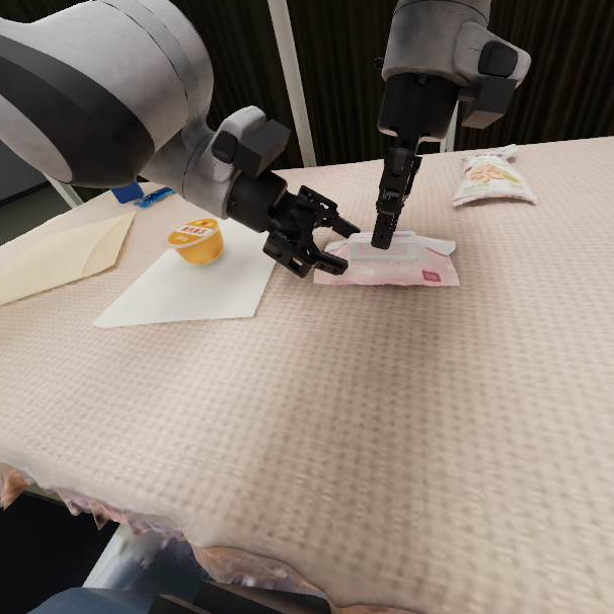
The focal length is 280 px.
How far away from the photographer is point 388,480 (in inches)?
7.57

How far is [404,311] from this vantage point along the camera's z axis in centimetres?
28.8

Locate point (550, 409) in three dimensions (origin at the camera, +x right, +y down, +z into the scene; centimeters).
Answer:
(17.9, 7.4, 19.2)

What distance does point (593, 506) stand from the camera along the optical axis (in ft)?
0.510

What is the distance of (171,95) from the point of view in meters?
0.223

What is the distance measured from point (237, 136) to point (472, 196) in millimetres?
351

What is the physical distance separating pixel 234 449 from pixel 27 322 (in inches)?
16.30

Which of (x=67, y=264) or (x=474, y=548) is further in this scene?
(x=67, y=264)

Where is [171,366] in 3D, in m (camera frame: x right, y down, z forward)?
(-0.139, 0.060, 0.315)

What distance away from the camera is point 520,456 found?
0.180m

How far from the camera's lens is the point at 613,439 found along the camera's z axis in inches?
6.75

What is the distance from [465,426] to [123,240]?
2.106ft

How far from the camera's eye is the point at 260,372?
0.920 ft

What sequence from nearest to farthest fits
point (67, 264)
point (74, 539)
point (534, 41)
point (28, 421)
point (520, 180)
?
point (28, 421)
point (520, 180)
point (74, 539)
point (67, 264)
point (534, 41)

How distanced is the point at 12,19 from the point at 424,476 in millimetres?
1510

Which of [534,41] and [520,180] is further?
[534,41]

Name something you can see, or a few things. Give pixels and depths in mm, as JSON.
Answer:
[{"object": "orange pudding cup", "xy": [193, 244], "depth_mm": 408}, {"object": "cream paper", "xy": [52, 261], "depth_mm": 589}]

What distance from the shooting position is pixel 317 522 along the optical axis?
18.9cm
